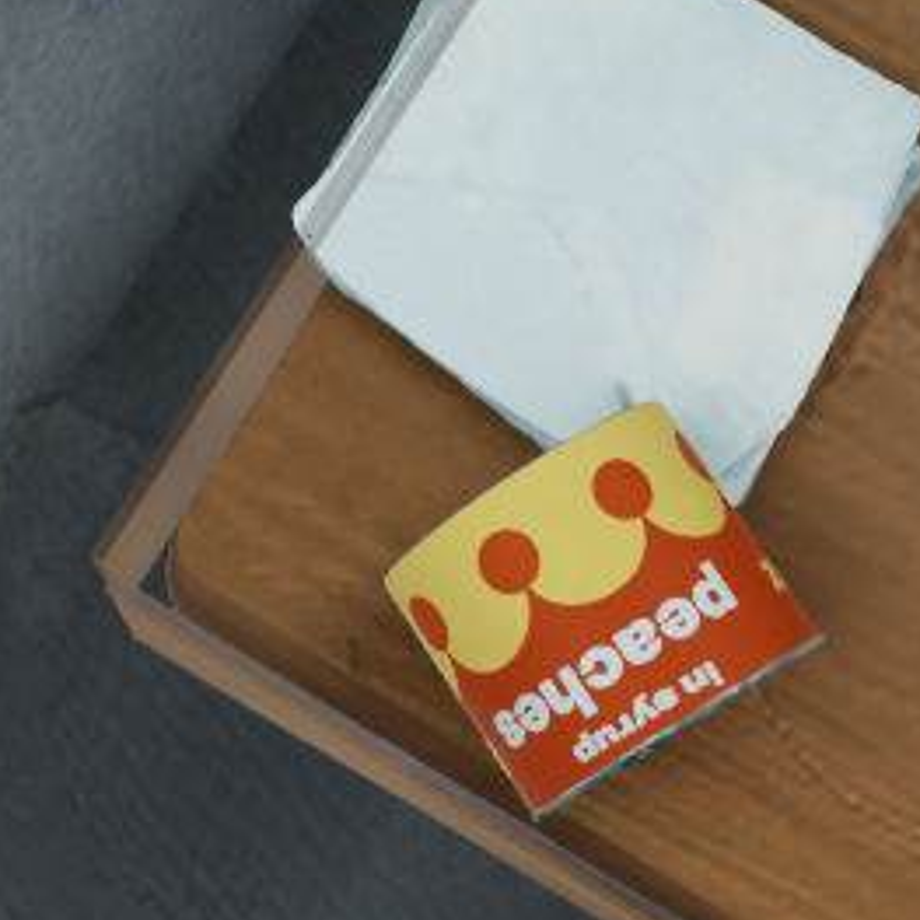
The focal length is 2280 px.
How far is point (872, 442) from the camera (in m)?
0.49
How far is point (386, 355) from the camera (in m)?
0.49
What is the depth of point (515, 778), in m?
0.44
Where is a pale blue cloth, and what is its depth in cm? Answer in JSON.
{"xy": [606, 152], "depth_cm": 49.3}
